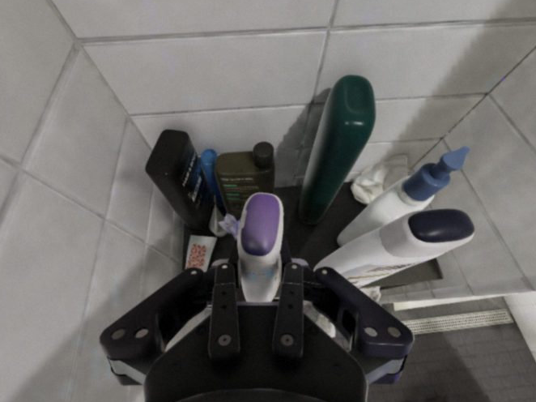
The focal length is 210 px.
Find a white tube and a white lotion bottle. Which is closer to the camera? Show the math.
White tube: at (194, 258), depth ≈ 34.0 cm
White lotion bottle: at (255, 227), depth ≈ 13.1 cm
Comparison: 13.1 < 34.0
Closer: white lotion bottle
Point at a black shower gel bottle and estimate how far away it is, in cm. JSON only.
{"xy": [196, 203], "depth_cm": 31.5}
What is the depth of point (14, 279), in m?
0.118
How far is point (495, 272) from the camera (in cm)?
27.6
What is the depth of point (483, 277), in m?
0.292
